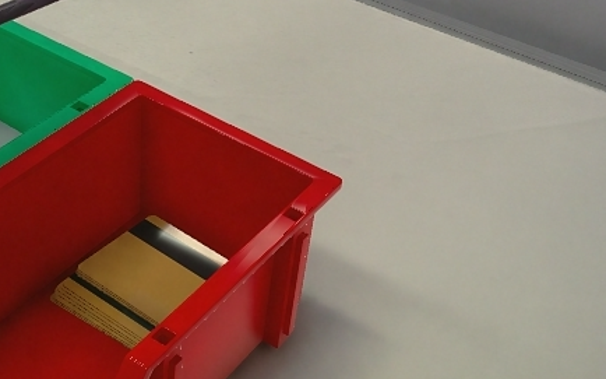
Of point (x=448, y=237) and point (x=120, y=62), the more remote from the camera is point (x=120, y=62).
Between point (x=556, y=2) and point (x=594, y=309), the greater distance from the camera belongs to point (x=556, y=2).
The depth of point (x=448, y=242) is 57 cm.
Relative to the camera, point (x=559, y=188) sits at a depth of 62 cm.
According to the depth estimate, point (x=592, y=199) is 61 cm from the camera.
